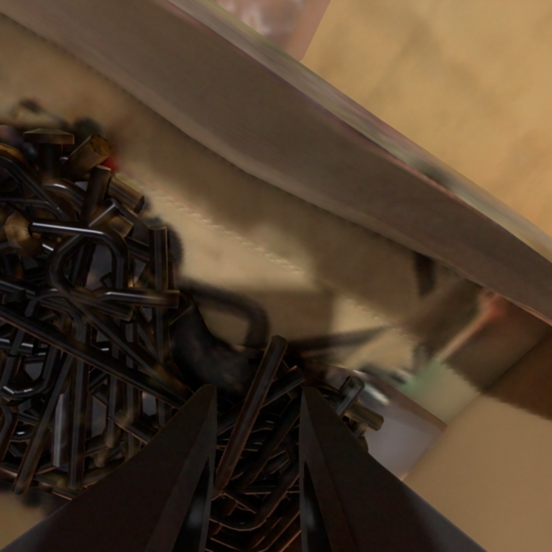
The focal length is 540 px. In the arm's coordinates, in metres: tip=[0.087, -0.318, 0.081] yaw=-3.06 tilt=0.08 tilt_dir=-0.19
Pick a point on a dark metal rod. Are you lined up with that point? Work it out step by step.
Dark metal rod: at (272, 359)
Spot straight below the gripper: (265, 368)
Error right in the picture ≈ 0.002 m
Error up in the picture ≈ 0.003 m
Picture right, in the arm's axes = (cos(yaw), sin(yaw)) = (cos(-3.06), sin(-3.06)) = (-0.997, -0.082)
Picture up, in the arm's axes = (-sin(yaw), cos(yaw)) = (0.082, -0.997)
Move = error right × picture right + error up × picture up = 0.002 × (-0.997, -0.082) + 0.003 × (0.082, -0.997) = (-0.002, -0.003) m
New position = tip + move = (0.087, -0.318) + (-0.002, -0.003) = (0.085, -0.321) m
Distance to move = √((-0.002)² + (-0.003)²) = 0.004 m
Lined up (within 0.02 m)? 0.004 < 0.02, so yes
